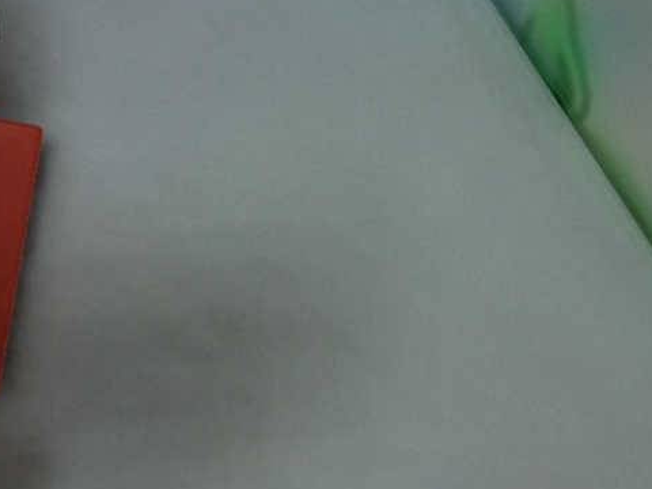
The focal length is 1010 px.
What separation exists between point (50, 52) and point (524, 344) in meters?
0.15

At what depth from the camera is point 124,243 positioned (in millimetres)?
245

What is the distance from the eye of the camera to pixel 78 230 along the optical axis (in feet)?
0.79

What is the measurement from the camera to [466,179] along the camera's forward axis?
0.900 ft

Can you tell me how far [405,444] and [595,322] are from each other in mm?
67

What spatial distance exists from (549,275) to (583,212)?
21 millimetres

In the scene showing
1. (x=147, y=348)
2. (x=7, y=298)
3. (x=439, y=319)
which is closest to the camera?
(x=7, y=298)

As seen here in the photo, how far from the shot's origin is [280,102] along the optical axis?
0.847 feet

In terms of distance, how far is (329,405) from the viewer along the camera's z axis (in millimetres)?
261

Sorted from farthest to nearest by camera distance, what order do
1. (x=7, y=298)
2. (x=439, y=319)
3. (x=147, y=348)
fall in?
(x=439, y=319)
(x=147, y=348)
(x=7, y=298)

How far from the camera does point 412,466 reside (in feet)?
0.88

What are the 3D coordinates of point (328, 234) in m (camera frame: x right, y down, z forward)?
(0.001, -0.003, 0.261)

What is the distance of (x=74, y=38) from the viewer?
242 millimetres

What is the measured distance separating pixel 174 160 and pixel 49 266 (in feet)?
0.13

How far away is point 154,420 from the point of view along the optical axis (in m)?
0.25

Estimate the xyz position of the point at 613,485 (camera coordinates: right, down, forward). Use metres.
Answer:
(0.082, 0.069, 0.288)

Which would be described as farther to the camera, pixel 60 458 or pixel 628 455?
pixel 628 455

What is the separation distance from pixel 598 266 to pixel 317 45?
0.10m

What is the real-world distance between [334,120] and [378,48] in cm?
2.3

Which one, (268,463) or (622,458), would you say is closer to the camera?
(268,463)

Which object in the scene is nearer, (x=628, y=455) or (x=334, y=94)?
(x=334, y=94)

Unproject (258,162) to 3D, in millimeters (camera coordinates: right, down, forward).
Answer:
(-17, -21, 256)

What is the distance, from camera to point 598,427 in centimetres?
28.6
